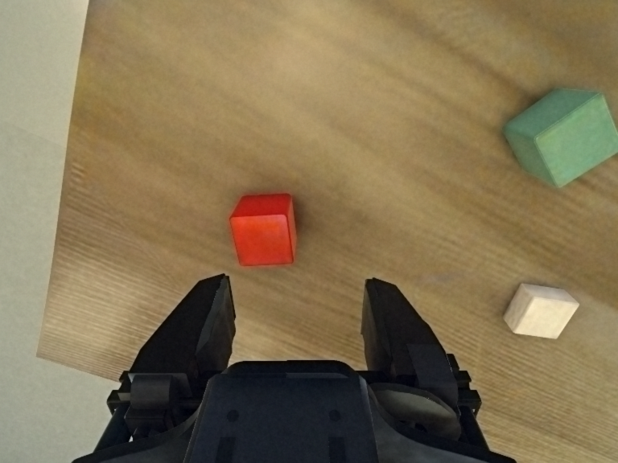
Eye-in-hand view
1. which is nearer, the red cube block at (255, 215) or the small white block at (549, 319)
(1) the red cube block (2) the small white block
1
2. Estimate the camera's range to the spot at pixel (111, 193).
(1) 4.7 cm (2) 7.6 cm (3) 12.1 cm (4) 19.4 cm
4
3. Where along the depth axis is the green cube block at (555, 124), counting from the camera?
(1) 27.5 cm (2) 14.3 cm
2
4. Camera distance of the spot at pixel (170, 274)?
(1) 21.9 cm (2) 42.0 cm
1
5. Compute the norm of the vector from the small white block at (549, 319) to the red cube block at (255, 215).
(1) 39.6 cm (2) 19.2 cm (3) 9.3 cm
2
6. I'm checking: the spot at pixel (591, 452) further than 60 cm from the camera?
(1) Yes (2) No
2
